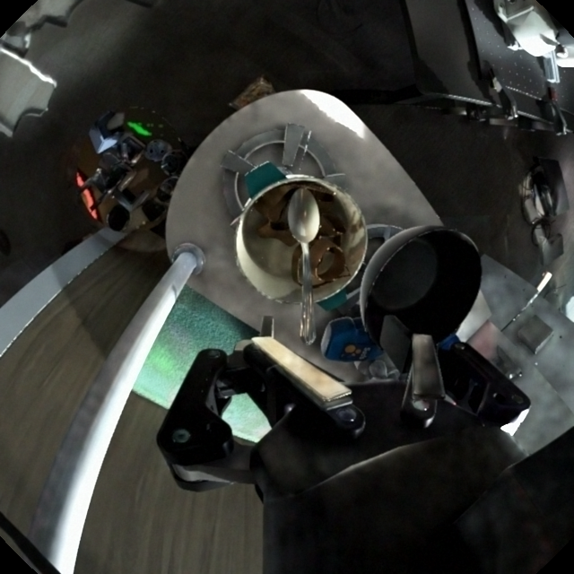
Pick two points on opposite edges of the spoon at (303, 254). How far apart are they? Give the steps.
True size ≈ 14.5 cm
Opposite edges: (303, 188), (303, 342)
Size in the image = 342 - 188 = 154 px
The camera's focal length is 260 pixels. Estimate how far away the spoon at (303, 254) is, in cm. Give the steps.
Distance from the camera = focal length · true size / size in the image = 260 · 14.5 / 154 = 24.5 cm
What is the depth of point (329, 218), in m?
0.27
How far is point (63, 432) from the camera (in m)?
0.36
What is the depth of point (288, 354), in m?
0.10
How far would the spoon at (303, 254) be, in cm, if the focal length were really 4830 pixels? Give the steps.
Distance from the camera = focal length · true size / size in the image = 4830 · 14.5 / 154 = 454.8 cm
